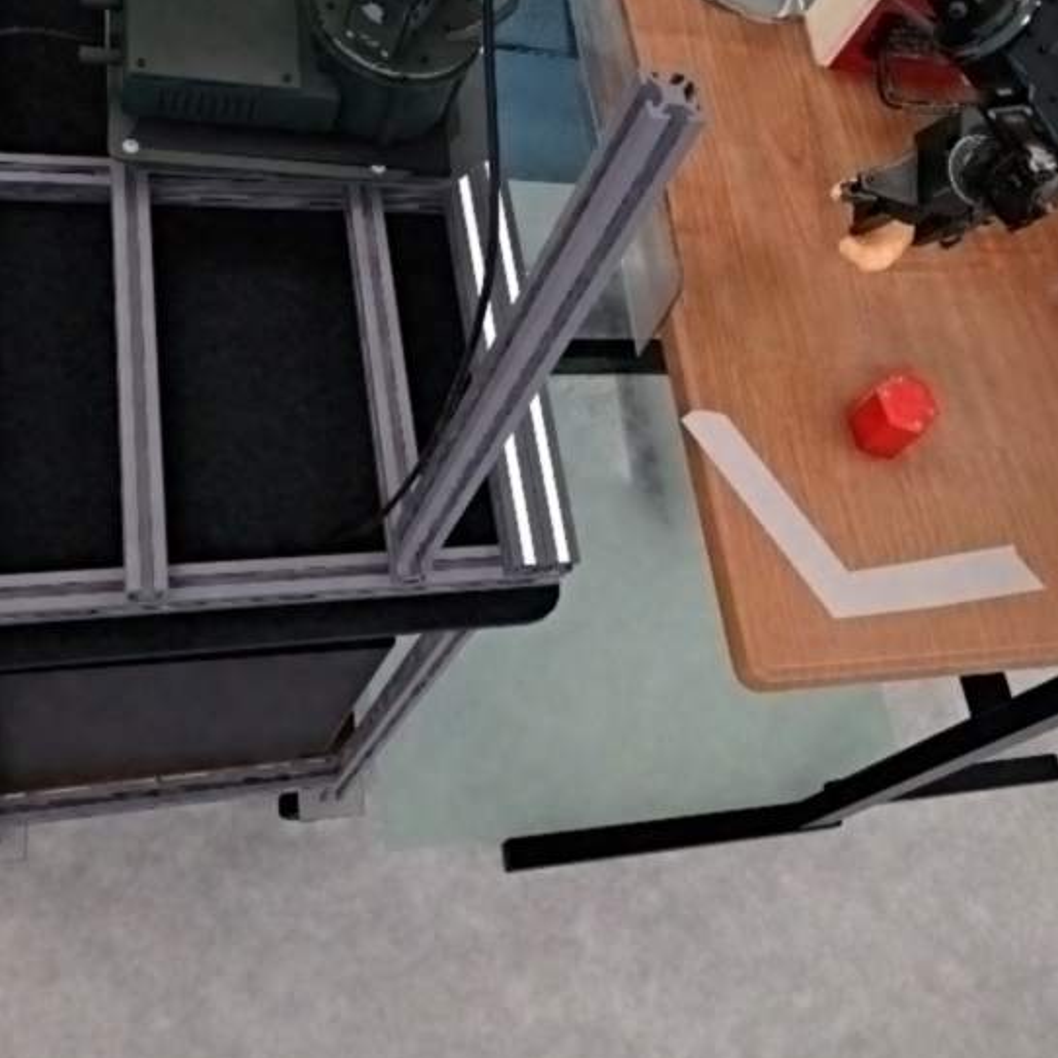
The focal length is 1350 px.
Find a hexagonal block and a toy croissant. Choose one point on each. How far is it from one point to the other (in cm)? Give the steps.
Hexagonal block: pixel (887, 437), depth: about 83.0 cm
Toy croissant: pixel (866, 256), depth: about 81.5 cm
Gap across the image: about 11.1 cm
Depth gap = 83.0 - 81.5 = 1.5 cm
Distance = sqrt(gap across the image^2 + depth gap^2) = sqrt(11.1^2 + 1.5^2) = 11.2 cm
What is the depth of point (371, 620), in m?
0.736
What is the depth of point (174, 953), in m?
1.198
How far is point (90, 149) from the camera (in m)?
0.820
